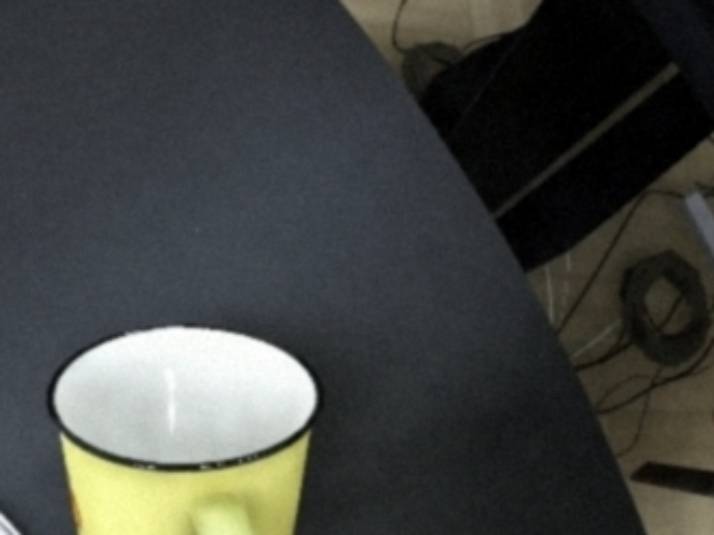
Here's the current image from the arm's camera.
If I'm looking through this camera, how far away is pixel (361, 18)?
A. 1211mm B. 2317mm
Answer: A
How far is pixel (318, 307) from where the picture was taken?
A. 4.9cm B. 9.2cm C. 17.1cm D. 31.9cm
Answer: D
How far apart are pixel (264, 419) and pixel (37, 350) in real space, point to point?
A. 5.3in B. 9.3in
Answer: A
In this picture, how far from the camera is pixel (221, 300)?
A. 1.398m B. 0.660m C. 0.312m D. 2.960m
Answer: C
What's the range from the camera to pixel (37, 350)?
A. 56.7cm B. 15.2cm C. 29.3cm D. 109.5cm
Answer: C
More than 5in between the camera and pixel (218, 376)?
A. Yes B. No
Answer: A
